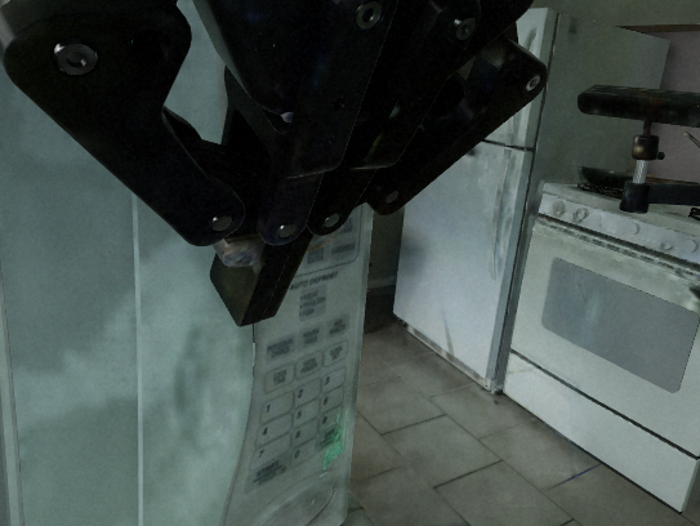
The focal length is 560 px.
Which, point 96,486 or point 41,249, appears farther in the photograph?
point 96,486

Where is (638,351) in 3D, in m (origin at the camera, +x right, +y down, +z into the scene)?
(0.930, 0.285, 1.737)

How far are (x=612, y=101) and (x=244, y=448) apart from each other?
60.9 centimetres

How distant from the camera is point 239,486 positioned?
274 millimetres

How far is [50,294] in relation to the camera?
0.627 feet

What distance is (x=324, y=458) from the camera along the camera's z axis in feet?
1.041

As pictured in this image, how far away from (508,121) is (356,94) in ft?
6.620

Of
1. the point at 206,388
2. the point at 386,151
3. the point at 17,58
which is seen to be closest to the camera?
the point at 17,58

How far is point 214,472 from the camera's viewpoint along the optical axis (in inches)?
10.18

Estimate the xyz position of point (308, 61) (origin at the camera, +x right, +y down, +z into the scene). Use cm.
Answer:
(-0.7, -3.6, 9.9)

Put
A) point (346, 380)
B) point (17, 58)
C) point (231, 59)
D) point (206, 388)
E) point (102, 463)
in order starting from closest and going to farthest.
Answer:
point (17, 58) → point (231, 59) → point (102, 463) → point (206, 388) → point (346, 380)

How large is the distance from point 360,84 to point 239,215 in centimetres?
3.8

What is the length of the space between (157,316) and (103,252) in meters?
0.032

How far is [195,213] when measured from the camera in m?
0.112

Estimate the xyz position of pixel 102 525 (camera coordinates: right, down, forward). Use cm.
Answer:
(-9.5, 10.1, 23.0)

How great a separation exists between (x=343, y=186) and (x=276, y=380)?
16.0cm

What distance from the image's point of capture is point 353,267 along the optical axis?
29.0cm

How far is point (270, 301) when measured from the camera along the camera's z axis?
0.534ft

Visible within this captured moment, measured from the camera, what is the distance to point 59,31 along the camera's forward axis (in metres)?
0.073

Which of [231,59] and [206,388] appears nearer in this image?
[231,59]

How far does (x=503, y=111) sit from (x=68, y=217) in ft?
0.457

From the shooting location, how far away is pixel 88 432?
0.214 m

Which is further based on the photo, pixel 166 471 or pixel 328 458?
pixel 328 458
